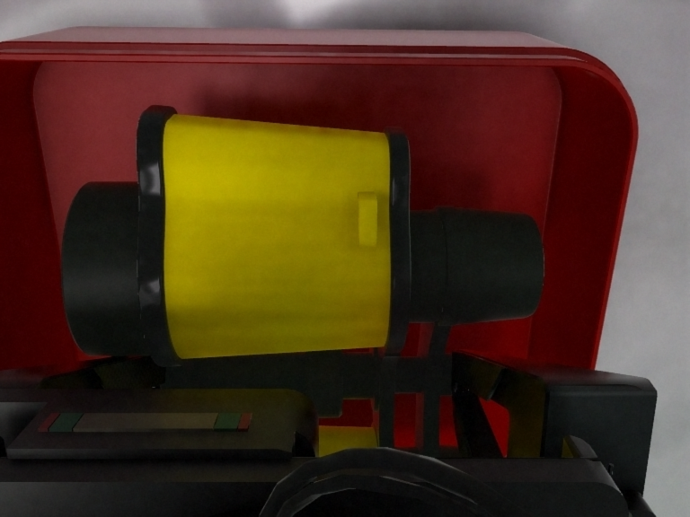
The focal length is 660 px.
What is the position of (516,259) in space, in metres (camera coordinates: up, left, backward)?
(0.000, -0.043, -0.164)

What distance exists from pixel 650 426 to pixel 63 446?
3.98 inches

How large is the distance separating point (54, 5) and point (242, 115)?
0.067 metres

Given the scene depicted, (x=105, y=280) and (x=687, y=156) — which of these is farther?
(x=687, y=156)

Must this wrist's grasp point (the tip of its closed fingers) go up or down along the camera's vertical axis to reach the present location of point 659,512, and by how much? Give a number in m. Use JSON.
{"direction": "down", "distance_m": 0.077}

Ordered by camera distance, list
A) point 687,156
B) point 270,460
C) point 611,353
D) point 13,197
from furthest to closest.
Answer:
point 611,353
point 687,156
point 13,197
point 270,460

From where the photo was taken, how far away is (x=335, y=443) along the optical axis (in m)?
0.194

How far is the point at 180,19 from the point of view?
21.0cm

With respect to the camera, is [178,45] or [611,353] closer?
[178,45]

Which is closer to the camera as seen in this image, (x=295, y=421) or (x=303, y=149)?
(x=295, y=421)

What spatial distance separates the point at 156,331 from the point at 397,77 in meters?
0.115

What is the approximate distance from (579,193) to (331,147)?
8.9 cm

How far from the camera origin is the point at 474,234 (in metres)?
0.165

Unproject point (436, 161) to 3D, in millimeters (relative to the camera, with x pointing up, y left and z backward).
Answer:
(33, -31, -226)

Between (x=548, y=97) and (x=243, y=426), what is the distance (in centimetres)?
16.1

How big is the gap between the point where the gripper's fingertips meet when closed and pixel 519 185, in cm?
9.8

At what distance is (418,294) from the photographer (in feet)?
0.538

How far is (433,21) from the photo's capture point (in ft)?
0.692

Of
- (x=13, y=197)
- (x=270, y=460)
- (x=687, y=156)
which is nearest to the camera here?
(x=270, y=460)

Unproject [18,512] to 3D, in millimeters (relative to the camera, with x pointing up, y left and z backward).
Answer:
(-37, 47, -96)

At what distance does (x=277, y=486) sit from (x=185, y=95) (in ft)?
0.587

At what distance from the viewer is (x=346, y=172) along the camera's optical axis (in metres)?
0.155

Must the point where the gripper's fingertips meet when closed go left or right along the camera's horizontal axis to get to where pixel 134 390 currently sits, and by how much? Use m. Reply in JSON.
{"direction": "left", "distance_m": 0.028}

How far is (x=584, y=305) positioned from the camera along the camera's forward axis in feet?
0.650

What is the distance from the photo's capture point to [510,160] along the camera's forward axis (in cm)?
22.6

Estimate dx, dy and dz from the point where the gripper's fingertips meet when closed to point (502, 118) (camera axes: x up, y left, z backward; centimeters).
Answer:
(8.2, -6.2, -2.1)

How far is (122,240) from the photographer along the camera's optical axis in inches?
6.01
